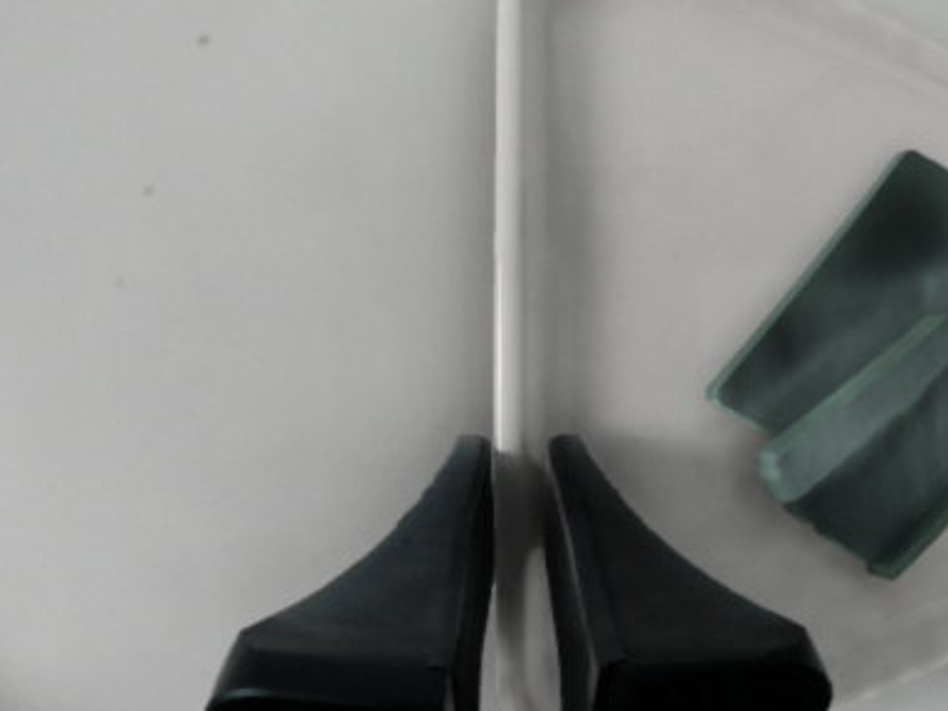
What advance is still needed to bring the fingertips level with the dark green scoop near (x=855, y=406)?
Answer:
roughly 0.015 metres
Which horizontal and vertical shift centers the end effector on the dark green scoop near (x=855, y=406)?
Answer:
right 0.076 metres, then up 0.007 metres
